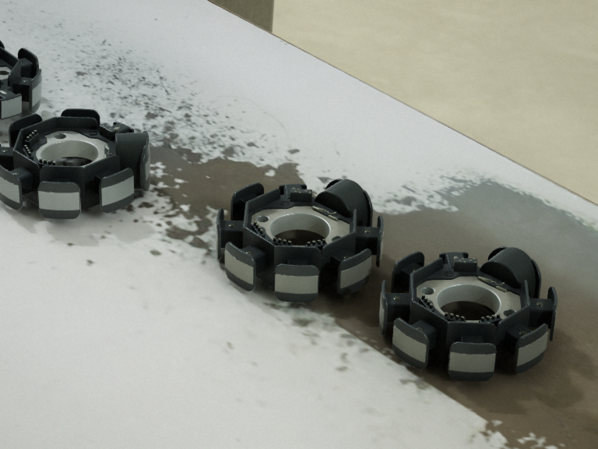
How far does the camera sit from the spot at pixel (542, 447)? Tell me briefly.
I'd say 86.4 centimeters.

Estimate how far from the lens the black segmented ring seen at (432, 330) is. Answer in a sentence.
The black segmented ring seen at (432, 330) sits about 90.5 centimeters away.

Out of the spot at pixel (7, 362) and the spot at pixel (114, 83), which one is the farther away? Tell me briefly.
That's the spot at pixel (114, 83).

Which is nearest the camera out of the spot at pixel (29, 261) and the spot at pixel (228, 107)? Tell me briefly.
The spot at pixel (29, 261).

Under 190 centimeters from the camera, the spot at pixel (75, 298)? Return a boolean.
True

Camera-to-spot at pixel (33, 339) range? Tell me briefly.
90.8 centimeters or so.

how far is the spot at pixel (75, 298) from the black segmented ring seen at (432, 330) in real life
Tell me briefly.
About 17.5 centimeters apart.

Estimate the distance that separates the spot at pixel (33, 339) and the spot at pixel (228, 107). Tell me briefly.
approx 26.2 centimeters

